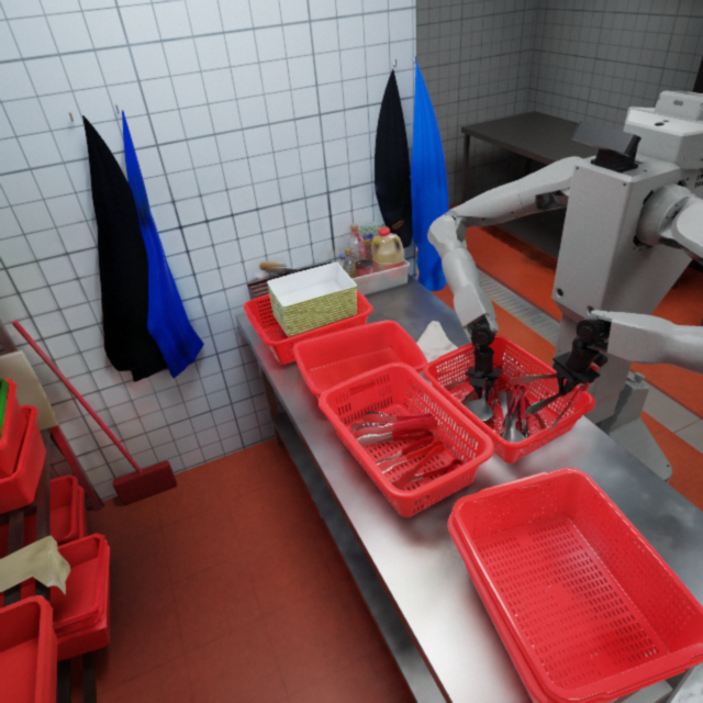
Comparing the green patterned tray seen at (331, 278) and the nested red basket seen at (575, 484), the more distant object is the green patterned tray.
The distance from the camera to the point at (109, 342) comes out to 2.08 metres.
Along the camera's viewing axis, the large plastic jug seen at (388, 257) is 2.26 metres out.
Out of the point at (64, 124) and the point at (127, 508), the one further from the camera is the point at (127, 508).
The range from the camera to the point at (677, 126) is 1.31 metres.
